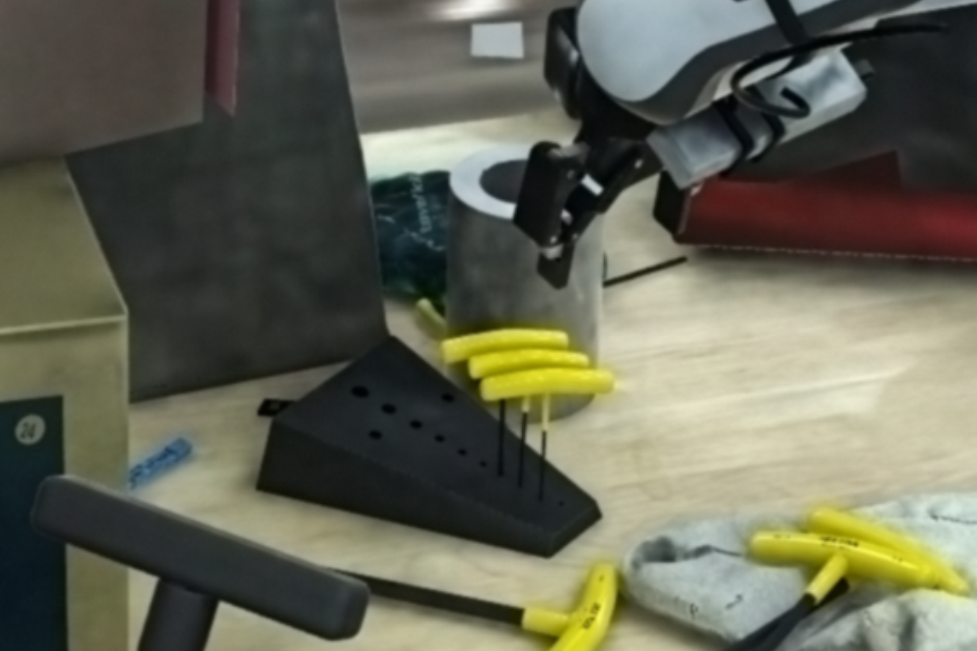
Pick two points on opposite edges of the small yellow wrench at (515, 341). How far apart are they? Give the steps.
Actual size ≈ 7.9 cm
Edges: (439, 350), (567, 336)
Size in pixels = √((567 - 439)² + (350 - 336)²) = 129 px
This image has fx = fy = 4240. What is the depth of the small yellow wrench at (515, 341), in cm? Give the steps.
Distance from the camera = focal length × actual size / size in pixels = 4240 × 7.9 / 129 = 259.7 cm
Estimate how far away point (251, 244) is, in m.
2.710
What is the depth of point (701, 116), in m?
2.344
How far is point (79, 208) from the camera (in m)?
2.279
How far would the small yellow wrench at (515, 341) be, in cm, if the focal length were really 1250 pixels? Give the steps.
Distance from the camera = focal length × actual size / size in pixels = 1250 × 7.9 / 129 = 76.6 cm
